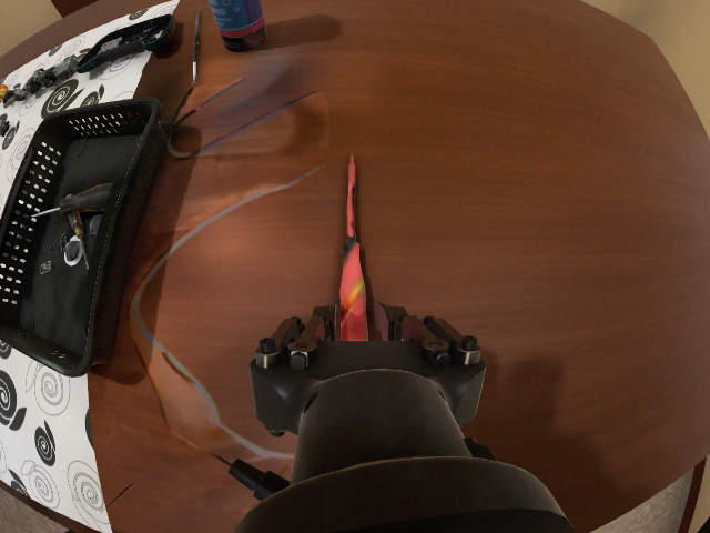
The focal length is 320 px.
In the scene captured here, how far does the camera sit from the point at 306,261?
25.1cm

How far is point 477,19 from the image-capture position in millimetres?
335

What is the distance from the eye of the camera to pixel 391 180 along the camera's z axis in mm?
270

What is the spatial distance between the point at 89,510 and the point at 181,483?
14.4 centimetres

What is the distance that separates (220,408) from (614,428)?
1.223 feet

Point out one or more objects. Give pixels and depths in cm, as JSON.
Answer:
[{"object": "controller circuit board", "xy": [34, 84], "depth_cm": 27.0}, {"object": "black plastic basket", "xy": [128, 159], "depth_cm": 20.9}, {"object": "red screwdriver", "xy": [350, 275], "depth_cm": 23.3}]

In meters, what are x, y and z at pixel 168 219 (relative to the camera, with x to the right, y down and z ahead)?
(-0.166, -0.042, 0.254)

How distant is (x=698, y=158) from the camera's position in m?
0.322

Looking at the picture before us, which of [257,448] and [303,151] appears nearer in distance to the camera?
[257,448]

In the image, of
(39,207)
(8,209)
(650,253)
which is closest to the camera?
(8,209)

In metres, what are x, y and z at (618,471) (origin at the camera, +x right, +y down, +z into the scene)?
(0.281, 0.219, 0.216)

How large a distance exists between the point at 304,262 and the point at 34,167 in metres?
0.334

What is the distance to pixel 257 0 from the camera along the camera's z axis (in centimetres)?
24.6

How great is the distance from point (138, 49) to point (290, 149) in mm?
288

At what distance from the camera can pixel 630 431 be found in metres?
0.226

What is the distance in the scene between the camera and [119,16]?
329mm

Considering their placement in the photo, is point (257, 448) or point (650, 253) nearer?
point (257, 448)

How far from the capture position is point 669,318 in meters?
0.255
